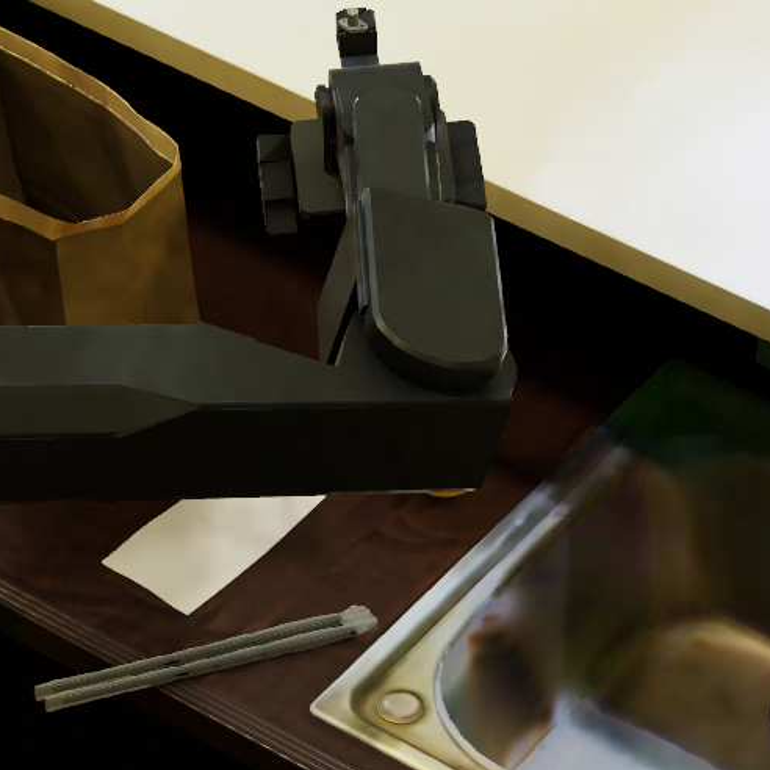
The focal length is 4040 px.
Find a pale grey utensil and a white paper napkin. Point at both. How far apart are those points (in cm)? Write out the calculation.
Pale grey utensil: at (235, 650), depth ~ 278.7 cm
White paper napkin: at (172, 564), depth ~ 284.6 cm
Offset in the image plane ~ 7.6 cm
Depth offset = 284.6 - 278.7 = 5.9 cm
Distance = sqrt(offset in the image plane**2 + depth offset**2) = sqrt(7.6**2 + 5.9**2) = 9.6 cm
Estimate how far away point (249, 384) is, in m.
2.207
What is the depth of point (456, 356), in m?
2.254
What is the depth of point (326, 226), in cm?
312.2
